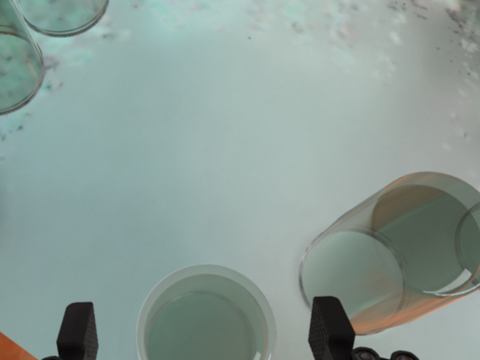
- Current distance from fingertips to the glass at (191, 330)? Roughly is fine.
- 3cm
